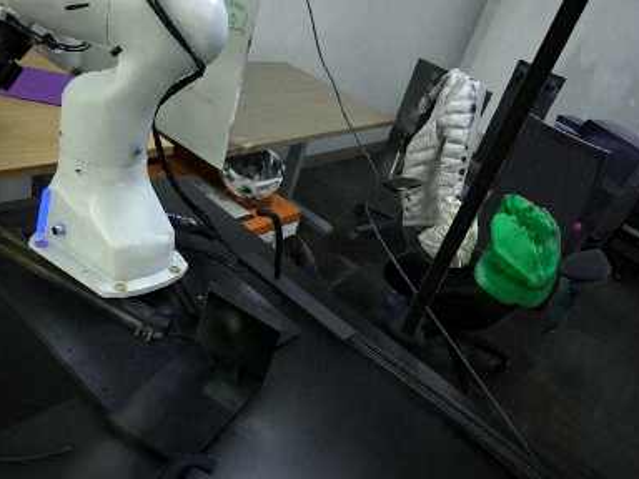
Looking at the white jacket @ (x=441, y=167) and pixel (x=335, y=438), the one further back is the white jacket @ (x=441, y=167).
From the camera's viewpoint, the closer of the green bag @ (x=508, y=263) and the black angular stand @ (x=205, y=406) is the black angular stand.
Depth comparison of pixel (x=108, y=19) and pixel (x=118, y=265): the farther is pixel (x=118, y=265).
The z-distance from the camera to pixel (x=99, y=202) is 699 millimeters.
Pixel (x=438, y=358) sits 2266 millimeters from the camera.
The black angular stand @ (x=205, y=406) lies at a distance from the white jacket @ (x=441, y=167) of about 1815 millimeters.
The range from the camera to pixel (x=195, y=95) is 1612 millimeters.
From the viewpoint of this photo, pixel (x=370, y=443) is 683 millimeters away.
